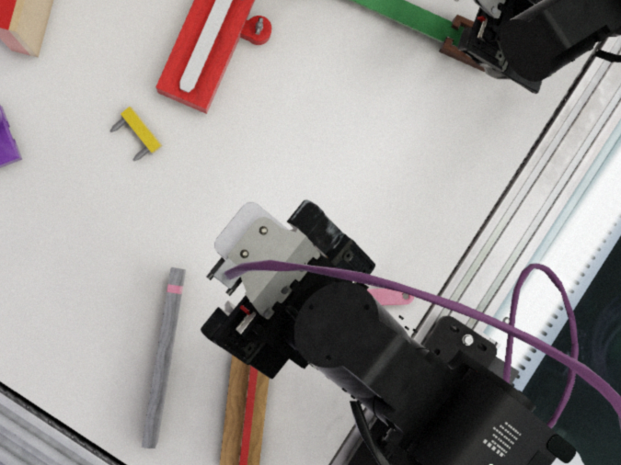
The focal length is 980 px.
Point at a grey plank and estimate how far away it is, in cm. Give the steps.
Position in the image: (155, 404)
Edges: (149, 448), (178, 268)
Apparent size = √((178 - 149)² + (448 - 268)²) = 182 px
Real size ≈ 18.7 cm
Depth = focal length × real size / apparent size = 980 × 18.7 / 182 = 100.7 cm
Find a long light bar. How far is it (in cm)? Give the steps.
Position in the image: (212, 5)
Edges: (190, 7), (266, 41)
Apparent size = √((266 - 190)² + (41 - 7)²) = 83 px
Real size ≈ 8.8 cm
Depth = focal length × real size / apparent size = 980 × 8.8 / 83 = 103.9 cm
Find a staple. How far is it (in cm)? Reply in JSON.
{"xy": [141, 131], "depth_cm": 105.0}
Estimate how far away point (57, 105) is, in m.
1.062
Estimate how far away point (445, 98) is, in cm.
107.2
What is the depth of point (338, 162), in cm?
106.6
